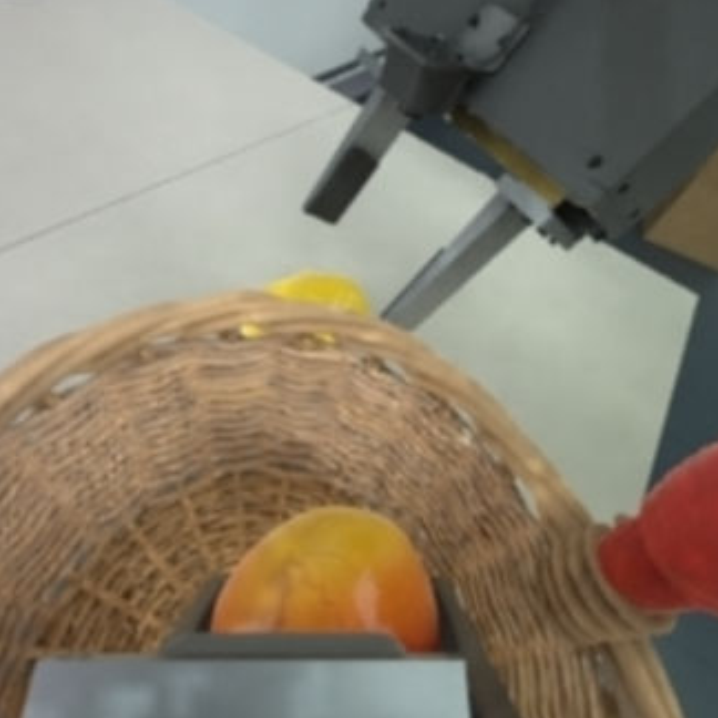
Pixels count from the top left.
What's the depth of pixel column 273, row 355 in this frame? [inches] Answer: 6.2 in
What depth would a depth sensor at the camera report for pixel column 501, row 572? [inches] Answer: 6.0 in
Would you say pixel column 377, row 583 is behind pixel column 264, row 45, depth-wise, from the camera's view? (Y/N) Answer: N
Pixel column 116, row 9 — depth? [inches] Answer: 20.6 in
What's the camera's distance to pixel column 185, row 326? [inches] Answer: 5.1 in
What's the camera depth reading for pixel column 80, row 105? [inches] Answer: 15.1 in
